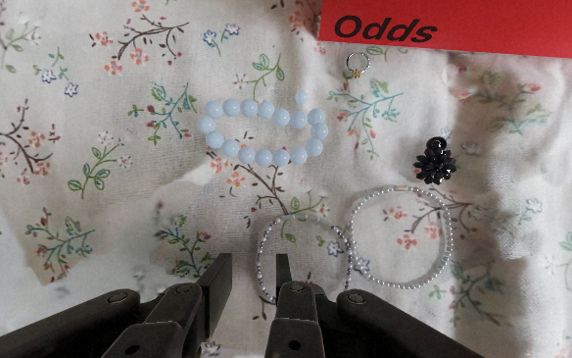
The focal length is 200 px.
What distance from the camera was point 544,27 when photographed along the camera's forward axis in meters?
0.11

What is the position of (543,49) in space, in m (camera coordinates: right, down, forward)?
(0.146, -0.074, 0.123)

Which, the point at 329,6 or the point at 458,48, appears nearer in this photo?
the point at 329,6

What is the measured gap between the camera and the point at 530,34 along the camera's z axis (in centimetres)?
11.3

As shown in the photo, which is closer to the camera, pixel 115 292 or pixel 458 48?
pixel 115 292

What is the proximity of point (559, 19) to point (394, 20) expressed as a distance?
7.3 centimetres

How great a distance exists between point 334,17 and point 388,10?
0.091 ft

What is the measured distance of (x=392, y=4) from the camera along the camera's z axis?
103 mm

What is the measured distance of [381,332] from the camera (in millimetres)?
53

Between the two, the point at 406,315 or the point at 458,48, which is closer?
the point at 406,315

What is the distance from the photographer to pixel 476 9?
10.2cm

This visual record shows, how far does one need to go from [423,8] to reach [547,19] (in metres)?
0.06

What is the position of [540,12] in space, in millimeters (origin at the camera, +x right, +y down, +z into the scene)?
(118, -78, 100)

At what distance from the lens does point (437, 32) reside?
11.9 centimetres

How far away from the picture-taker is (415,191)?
5.00 inches

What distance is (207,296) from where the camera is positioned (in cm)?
7.4

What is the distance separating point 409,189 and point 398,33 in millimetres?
94
